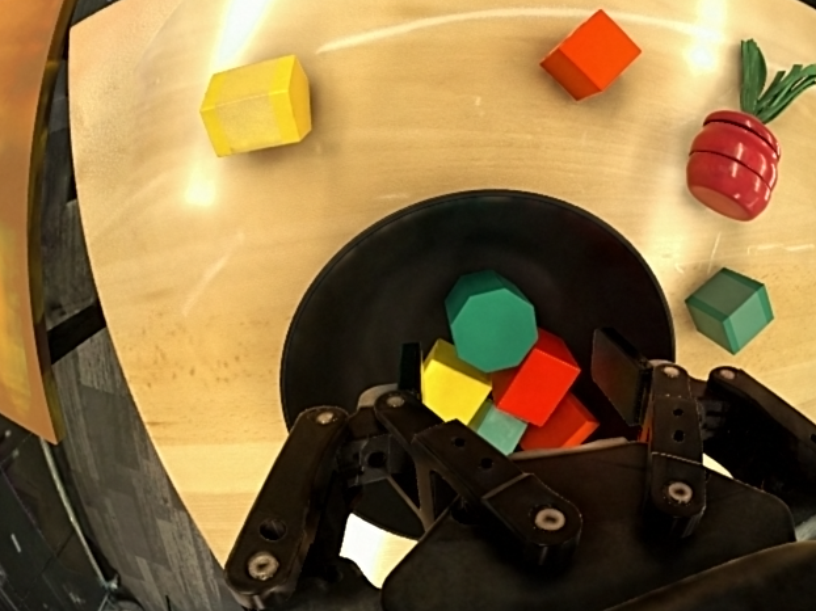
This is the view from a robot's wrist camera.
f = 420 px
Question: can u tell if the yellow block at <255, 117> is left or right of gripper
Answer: left

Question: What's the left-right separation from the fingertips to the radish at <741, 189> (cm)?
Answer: 11.9 cm to the right

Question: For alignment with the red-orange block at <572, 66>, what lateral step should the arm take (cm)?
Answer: 3.4 cm to the right

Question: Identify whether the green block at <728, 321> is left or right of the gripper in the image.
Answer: right

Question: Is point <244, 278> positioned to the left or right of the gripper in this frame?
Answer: left

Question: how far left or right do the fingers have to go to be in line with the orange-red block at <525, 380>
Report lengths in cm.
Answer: 1.4 cm to the right

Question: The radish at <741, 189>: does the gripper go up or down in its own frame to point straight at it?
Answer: up

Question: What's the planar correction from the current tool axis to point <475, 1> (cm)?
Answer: 0.4 cm to the left, 15.9 cm up

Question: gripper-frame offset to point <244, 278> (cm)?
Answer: 12.6 cm to the left, 2.0 cm up, 5.9 cm forward

